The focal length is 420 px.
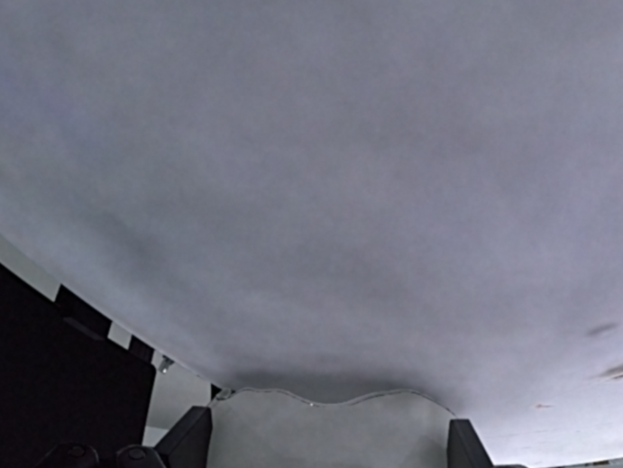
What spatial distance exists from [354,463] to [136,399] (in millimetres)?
668

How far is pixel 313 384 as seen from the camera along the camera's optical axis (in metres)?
0.153

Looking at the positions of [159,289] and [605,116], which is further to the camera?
[159,289]

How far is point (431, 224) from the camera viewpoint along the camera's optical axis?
6.6 centimetres

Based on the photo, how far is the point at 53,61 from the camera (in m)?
0.046

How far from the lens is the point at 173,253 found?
0.272 feet

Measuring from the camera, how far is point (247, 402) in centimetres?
14.3

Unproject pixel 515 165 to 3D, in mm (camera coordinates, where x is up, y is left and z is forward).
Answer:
(10, -27, 52)

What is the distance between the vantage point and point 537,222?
2.40 inches

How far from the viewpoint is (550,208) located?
0.190ft

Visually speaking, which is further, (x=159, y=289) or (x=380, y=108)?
(x=159, y=289)

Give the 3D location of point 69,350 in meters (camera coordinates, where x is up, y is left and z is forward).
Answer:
(-0.165, 0.366, 0.545)

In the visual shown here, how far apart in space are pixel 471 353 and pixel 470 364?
10mm

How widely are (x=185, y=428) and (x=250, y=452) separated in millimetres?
23

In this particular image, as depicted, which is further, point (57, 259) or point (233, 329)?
point (233, 329)

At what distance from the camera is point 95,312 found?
1.883 ft

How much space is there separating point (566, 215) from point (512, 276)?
0.020 m

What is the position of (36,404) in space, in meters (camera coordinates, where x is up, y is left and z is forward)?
(-0.224, 0.388, 0.466)

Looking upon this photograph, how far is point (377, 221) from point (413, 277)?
1.9 cm

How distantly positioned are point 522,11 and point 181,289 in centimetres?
8.8

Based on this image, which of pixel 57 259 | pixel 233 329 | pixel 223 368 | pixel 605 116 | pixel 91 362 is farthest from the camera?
pixel 91 362

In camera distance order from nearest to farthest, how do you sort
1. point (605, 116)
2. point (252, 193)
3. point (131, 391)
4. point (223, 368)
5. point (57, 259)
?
point (605, 116)
point (252, 193)
point (57, 259)
point (223, 368)
point (131, 391)

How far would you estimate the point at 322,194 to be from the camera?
6.3 cm
